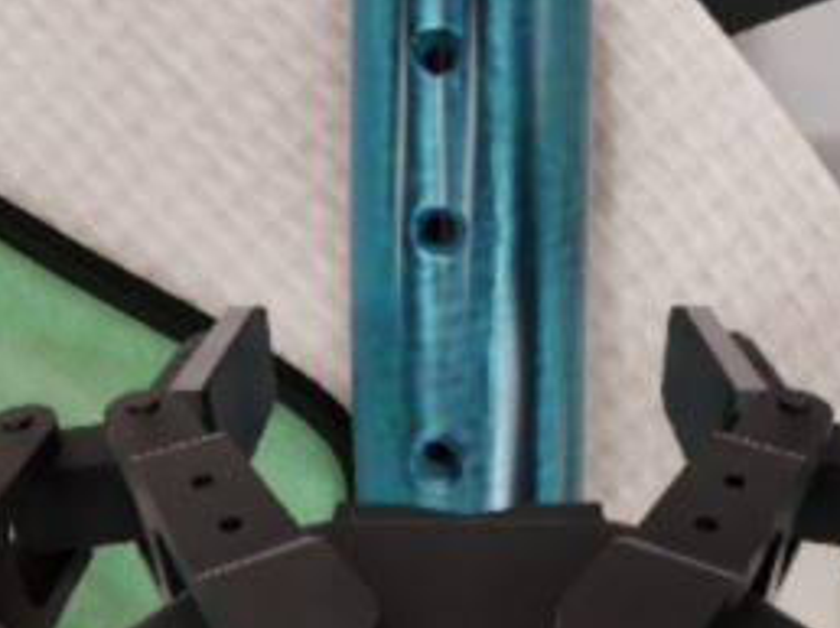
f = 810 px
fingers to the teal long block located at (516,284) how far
The distance from the fingertips to the teal long block located at (516,284) is 27 mm.

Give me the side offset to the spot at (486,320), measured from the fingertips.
The side-to-side move that centers the gripper on the spot at (486,320) is 4 mm to the right.

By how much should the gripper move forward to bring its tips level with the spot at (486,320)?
The spot at (486,320) lies ahead of the gripper tips, along the gripper axis, by 22 mm.

